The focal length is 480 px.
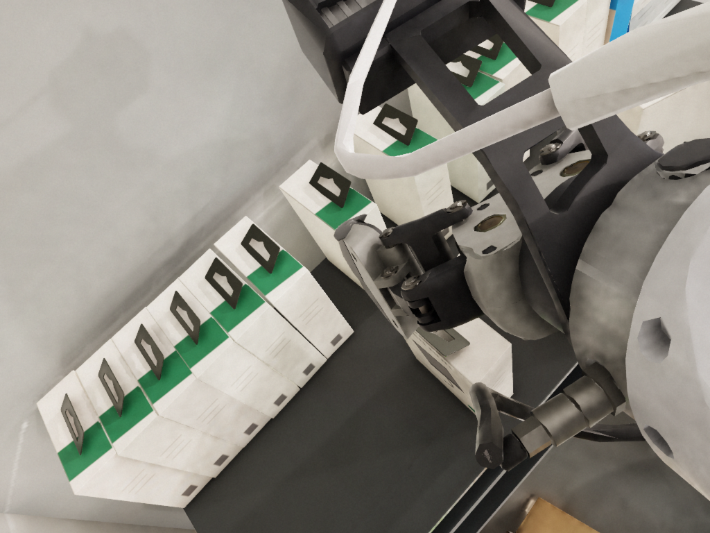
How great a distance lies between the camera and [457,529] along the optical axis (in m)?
0.897

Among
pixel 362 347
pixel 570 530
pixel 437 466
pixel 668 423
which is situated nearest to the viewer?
pixel 668 423

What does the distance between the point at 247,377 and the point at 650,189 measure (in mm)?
415

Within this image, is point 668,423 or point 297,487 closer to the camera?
point 668,423

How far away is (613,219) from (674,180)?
0.014 m

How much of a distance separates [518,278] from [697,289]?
0.076 m

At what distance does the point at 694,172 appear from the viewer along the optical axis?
0.098 metres

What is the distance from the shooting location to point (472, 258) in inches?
6.51

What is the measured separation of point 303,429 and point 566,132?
1.400 ft

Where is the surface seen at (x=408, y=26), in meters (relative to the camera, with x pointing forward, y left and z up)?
(0.133, -0.015, 0.066)

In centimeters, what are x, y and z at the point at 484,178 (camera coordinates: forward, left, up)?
(56.8, -15.2, 10.3)

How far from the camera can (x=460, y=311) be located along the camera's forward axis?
182 mm

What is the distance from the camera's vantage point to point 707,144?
101mm

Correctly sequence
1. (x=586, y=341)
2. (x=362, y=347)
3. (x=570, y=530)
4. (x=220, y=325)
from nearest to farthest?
(x=586, y=341) → (x=220, y=325) → (x=362, y=347) → (x=570, y=530)

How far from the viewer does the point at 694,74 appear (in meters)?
0.034

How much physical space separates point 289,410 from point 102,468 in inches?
7.75

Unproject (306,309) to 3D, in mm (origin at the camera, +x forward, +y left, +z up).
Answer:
(468, 47, -42)

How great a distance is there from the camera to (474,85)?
0.483 m

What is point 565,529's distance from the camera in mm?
1105

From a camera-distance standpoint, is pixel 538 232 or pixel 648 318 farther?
pixel 538 232

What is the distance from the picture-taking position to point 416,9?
0.432 feet

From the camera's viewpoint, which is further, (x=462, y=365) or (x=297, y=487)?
(x=297, y=487)

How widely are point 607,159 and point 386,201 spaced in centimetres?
46.7
